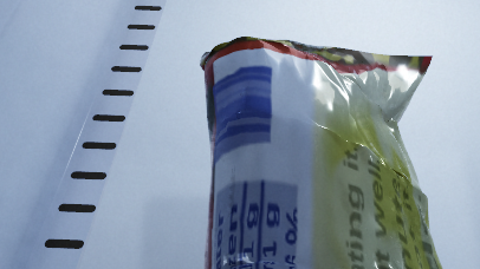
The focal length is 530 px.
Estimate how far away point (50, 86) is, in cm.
23.4
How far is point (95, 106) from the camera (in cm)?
26.9
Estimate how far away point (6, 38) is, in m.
0.202
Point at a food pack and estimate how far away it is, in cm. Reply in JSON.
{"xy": [307, 229], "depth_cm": 11.1}
